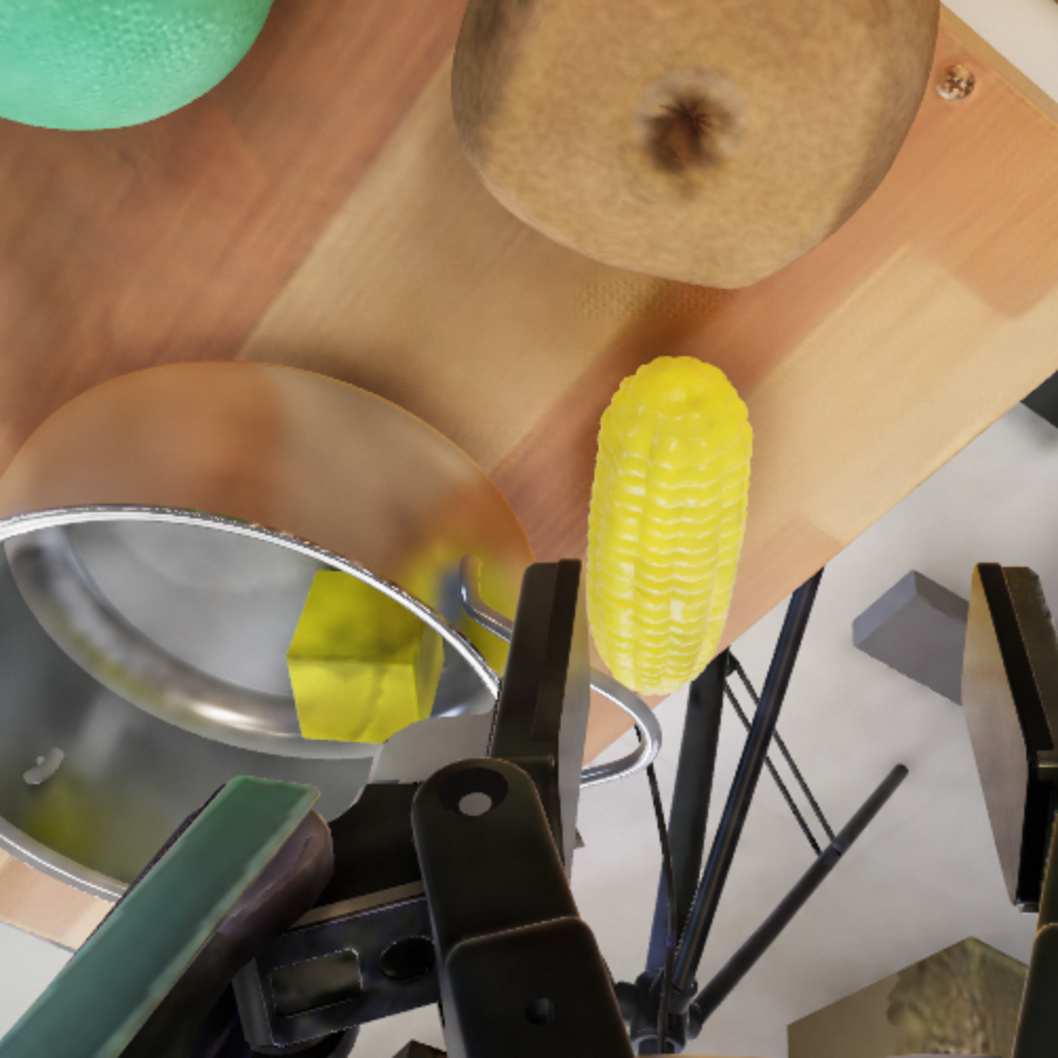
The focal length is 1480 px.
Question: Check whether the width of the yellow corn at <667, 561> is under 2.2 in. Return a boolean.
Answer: True

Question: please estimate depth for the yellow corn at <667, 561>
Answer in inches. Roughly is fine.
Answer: 12 in

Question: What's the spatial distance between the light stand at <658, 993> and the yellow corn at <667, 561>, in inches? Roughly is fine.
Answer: 22 in

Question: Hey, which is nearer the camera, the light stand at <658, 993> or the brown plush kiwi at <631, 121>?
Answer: The brown plush kiwi

